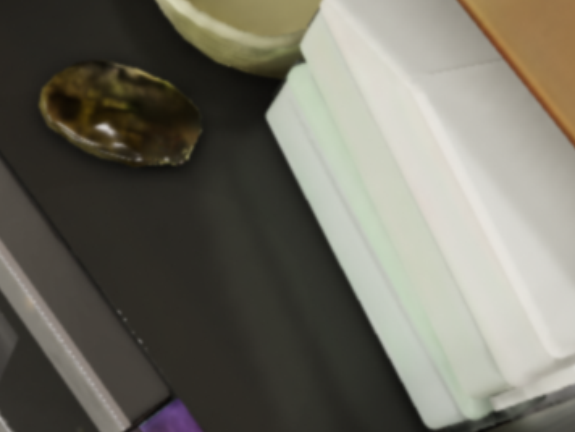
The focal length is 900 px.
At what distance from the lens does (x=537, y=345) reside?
37.7 cm

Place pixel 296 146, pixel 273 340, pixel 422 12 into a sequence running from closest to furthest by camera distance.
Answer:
pixel 422 12, pixel 273 340, pixel 296 146

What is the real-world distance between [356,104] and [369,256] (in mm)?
86

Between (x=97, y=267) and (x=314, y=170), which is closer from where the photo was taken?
(x=97, y=267)

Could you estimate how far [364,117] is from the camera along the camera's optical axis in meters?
0.437

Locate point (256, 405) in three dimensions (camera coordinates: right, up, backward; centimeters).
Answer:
(-1.6, -9.6, -45.9)

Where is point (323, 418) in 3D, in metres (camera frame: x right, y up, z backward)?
(0.019, -0.104, -0.470)

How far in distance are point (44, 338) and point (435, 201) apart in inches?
8.12

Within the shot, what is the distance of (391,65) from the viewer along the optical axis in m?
0.413

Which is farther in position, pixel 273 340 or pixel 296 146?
pixel 296 146

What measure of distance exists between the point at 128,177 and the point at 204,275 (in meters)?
0.067

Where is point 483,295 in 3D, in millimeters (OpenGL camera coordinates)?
(84, -34, -395)

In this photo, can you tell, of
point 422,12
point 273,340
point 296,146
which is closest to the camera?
point 422,12

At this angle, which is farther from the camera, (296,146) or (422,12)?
(296,146)

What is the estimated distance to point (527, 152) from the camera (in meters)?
0.412

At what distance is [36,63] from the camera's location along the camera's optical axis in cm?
49.0

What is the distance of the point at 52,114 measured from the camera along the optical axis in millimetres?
471

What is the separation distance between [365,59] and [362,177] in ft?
0.197

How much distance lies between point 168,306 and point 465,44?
0.640ft

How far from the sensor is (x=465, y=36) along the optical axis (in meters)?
0.440

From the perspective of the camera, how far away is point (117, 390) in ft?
1.432

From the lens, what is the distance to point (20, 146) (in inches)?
18.36

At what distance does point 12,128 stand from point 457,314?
0.805ft
